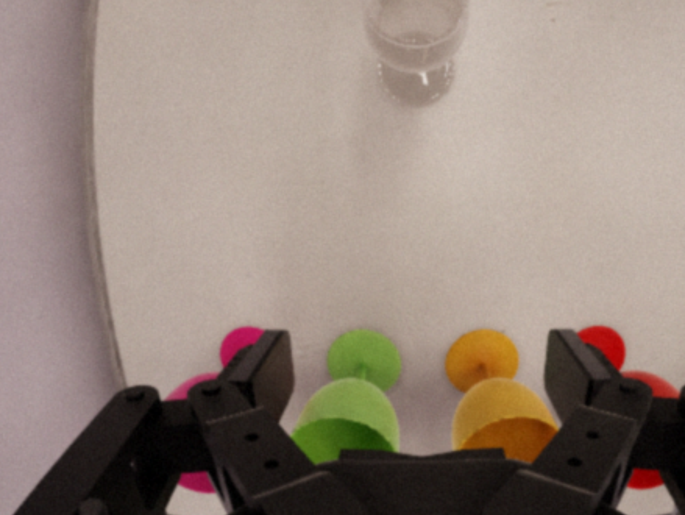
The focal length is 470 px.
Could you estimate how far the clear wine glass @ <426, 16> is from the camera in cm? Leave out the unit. 27.5
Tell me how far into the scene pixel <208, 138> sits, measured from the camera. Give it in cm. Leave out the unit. 44.4
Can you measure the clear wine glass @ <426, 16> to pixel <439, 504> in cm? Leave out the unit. 28.7
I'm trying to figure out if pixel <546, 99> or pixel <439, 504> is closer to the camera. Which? pixel <439, 504>
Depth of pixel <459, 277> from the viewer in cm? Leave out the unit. 43.8
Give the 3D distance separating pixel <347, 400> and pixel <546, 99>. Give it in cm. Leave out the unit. 31.3
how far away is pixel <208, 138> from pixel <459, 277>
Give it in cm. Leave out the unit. 27.8
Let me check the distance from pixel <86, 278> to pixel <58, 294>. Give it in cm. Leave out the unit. 5.6
